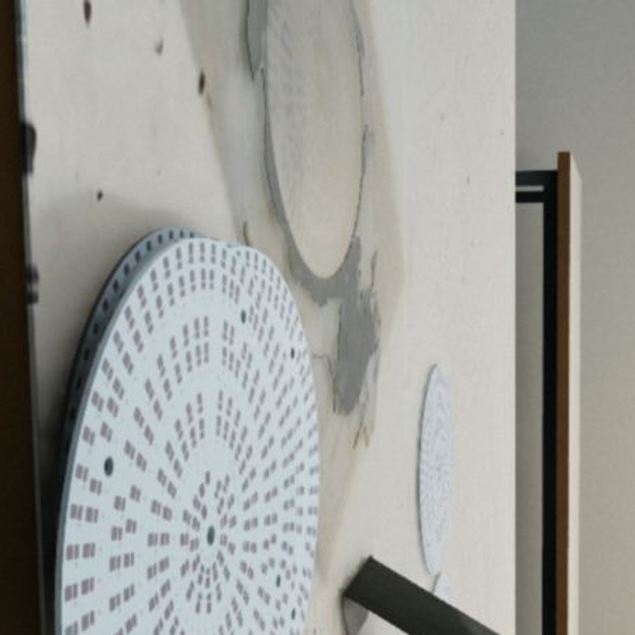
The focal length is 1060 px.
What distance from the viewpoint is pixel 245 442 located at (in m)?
0.249

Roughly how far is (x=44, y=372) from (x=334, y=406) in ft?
0.684

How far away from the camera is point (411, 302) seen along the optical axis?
0.569 meters

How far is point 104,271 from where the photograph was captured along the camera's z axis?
0.740 feet

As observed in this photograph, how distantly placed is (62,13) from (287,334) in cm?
11.1

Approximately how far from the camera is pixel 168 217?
0.258 metres

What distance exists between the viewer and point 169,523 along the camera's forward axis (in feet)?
0.677

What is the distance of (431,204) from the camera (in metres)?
0.631

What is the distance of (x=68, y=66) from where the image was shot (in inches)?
8.33

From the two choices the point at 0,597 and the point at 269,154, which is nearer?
the point at 0,597

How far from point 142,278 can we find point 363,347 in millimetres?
258

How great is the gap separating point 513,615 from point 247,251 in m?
1.014

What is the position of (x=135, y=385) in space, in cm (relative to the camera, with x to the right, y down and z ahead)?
(-3.3, 1.2, 19.2)

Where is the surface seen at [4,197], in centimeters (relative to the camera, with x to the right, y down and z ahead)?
(-5.8, -2.2, 20.0)

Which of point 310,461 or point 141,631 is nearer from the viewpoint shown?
point 141,631

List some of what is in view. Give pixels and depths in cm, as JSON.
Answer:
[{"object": "grey paste scraper", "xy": [358, 596], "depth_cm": 41.6}, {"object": "round board", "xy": [431, 478], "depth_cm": 61.8}]

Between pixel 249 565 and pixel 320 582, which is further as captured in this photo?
pixel 320 582

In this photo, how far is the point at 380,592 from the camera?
1.409 ft
